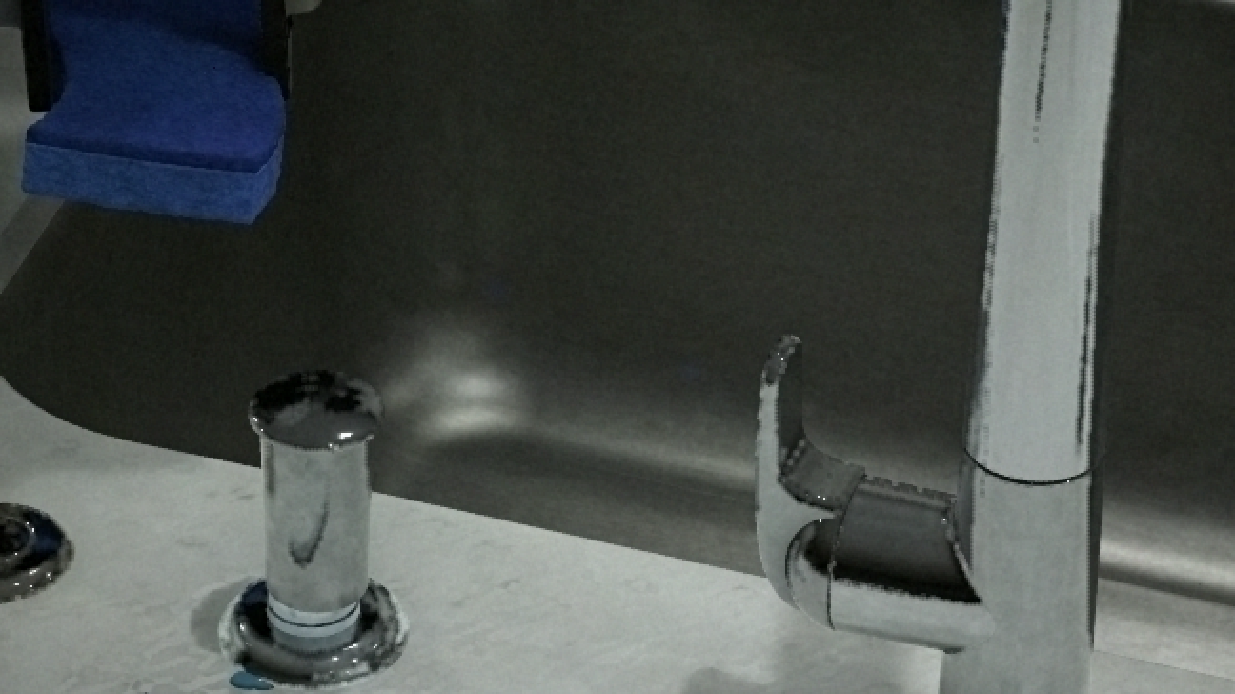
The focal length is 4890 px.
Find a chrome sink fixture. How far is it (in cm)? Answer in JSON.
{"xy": [298, 639], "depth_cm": 139.0}
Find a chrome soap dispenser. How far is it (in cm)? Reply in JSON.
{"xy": [332, 437], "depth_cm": 134.8}
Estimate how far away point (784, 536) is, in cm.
133.0
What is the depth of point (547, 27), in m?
1.84
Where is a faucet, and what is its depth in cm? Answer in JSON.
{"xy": [1079, 130], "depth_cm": 122.0}
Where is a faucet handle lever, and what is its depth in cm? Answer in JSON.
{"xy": [797, 567], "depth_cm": 132.6}
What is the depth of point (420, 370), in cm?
190.0
